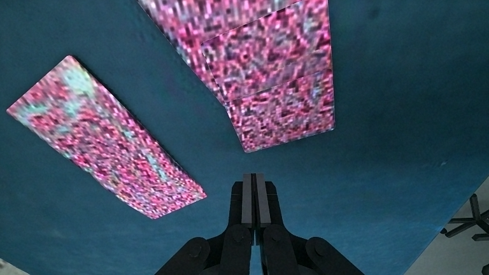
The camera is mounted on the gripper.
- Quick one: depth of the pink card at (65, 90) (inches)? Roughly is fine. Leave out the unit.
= 6
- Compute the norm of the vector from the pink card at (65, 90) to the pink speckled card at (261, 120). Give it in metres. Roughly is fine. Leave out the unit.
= 0.16
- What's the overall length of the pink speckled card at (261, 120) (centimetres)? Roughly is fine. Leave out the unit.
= 9
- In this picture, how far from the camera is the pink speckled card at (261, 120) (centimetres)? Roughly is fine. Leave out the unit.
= 16
